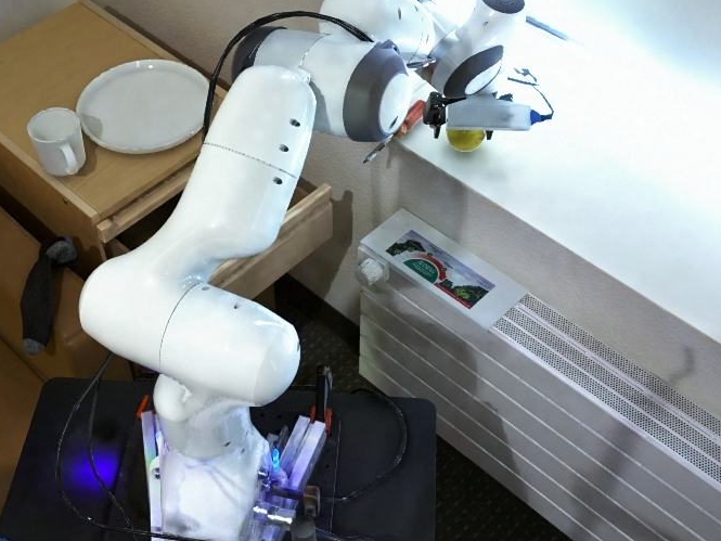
For the white plate at 144,121 versus the black sock at 39,332, closer to the camera is the black sock.
In camera coordinates, the spot at pixel 209,192 has a depth of 1.01 meters.
The camera depth at the white mug at 52,149 is 1.71 meters.
